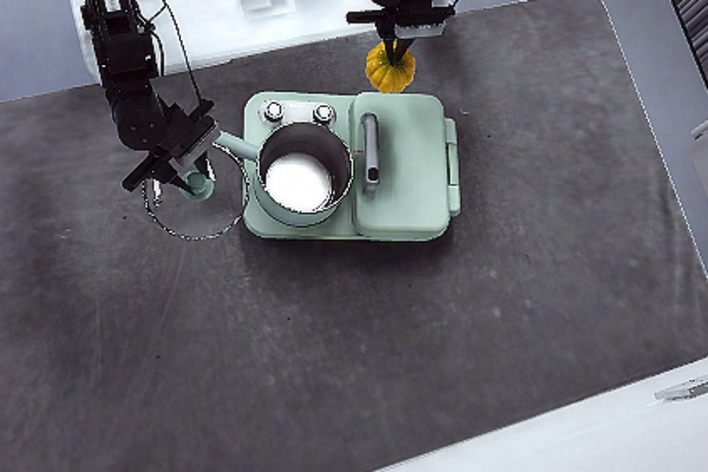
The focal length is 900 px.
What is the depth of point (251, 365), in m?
1.500
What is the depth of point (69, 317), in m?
1.456
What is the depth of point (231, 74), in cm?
162.0
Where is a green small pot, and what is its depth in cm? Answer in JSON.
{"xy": [295, 183], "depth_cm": 154.1}
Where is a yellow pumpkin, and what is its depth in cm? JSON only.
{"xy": [380, 67], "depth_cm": 144.5}
